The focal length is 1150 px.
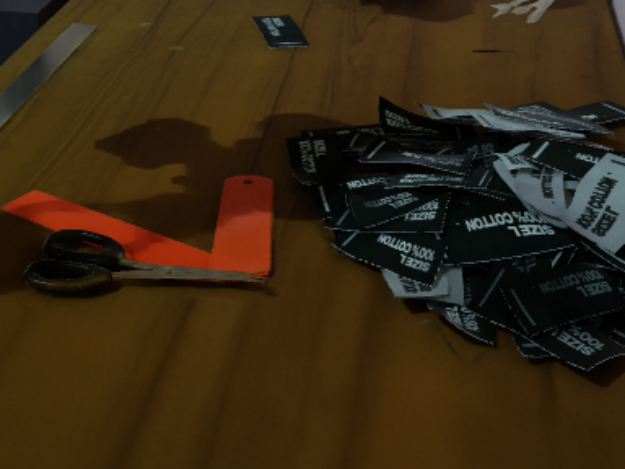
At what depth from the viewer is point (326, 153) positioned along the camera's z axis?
2.968 feet

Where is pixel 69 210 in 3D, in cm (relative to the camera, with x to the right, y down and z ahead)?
(-17.4, -1.7, 82.4)

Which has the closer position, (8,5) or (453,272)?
(453,272)

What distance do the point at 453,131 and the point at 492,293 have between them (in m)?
0.244

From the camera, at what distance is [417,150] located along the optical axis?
881 millimetres

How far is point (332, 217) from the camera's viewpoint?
2.651 ft

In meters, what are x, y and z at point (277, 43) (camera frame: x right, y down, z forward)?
(-0.034, -0.187, 1.130)

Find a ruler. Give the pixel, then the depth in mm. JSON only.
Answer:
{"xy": [21, 85], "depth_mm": 1022}

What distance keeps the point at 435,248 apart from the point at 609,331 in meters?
0.126

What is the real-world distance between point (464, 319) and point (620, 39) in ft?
2.060

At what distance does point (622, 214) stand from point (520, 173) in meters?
0.084

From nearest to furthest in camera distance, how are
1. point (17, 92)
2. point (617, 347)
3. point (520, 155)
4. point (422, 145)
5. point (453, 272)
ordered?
point (617, 347) → point (453, 272) → point (520, 155) → point (422, 145) → point (17, 92)

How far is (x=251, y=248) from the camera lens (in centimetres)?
78.0

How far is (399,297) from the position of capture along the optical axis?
2.344 ft

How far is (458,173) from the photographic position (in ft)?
2.708

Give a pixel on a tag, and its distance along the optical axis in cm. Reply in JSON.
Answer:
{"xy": [609, 194], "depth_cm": 77.9}

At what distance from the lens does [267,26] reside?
1.169 meters

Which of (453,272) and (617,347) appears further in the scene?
(453,272)

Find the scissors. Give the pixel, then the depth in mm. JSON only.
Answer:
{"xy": [116, 253], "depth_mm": 754}

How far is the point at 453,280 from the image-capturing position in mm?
743
